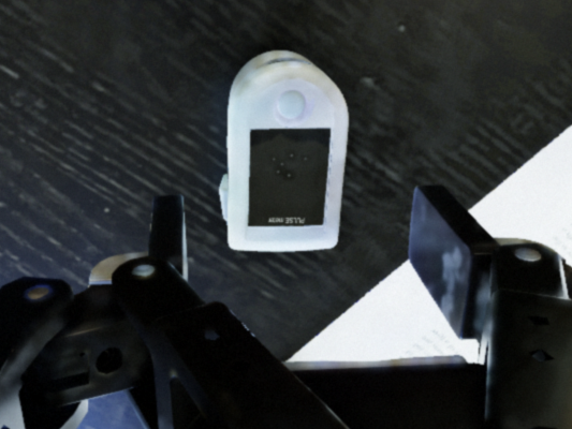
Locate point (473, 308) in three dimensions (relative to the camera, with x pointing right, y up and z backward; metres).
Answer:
(0.038, -0.019, -0.140)

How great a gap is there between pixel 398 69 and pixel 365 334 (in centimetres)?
10.7

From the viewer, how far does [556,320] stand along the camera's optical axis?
3.95 inches

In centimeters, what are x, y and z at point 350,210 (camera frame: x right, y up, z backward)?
(2.3, 0.2, -24.9)

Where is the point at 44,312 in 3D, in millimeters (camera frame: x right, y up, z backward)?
(-40, -16, -106)

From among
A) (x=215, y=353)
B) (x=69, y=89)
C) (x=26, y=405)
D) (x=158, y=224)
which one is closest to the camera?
(x=215, y=353)

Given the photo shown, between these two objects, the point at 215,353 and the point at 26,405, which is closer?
the point at 215,353

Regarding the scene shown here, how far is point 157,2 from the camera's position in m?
0.208

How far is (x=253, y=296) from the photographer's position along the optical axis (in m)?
0.259

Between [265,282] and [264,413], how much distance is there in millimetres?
177

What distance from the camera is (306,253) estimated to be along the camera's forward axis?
25.4 centimetres

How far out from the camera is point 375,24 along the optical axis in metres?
0.221

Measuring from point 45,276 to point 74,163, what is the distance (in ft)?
0.158

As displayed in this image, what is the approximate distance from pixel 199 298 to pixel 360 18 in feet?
0.462

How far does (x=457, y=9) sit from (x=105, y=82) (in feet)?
0.394

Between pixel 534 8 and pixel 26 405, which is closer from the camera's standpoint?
pixel 26 405

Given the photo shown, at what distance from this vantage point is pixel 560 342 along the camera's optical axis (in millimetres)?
95

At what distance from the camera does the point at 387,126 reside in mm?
237

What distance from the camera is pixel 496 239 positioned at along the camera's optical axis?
14.6 cm

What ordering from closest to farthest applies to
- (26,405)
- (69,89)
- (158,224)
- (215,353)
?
(215,353) < (26,405) < (158,224) < (69,89)

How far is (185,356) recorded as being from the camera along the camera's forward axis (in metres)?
0.090

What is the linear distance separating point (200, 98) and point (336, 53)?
4.9cm
